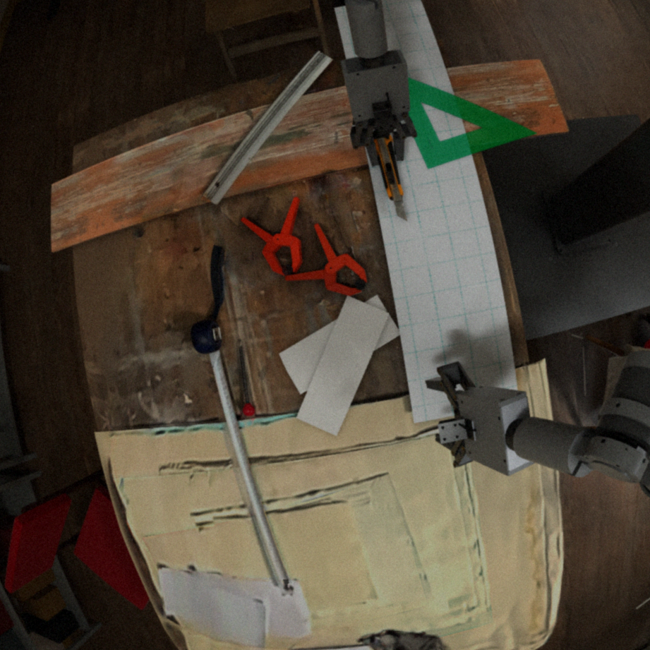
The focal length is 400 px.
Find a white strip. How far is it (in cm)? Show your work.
Pixel: (325, 401)
Endpoints: (316, 427), (368, 304)
Span in the image = sqrt((368 - 316)**2 + (427 - 304)**2) = 134 px
Physical span ~ 24.7 cm
Depth = focal length * physical span / span in the image = 400 * 24.7 / 134 = 73.7 cm
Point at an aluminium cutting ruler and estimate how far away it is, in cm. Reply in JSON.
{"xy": [306, 70], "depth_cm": 77.1}
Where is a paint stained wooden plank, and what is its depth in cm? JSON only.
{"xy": [88, 193], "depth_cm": 81.8}
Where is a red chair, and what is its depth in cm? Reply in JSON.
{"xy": [42, 526], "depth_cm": 78.0}
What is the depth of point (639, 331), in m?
1.28
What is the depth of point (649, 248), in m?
0.91
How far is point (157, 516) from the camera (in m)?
0.73
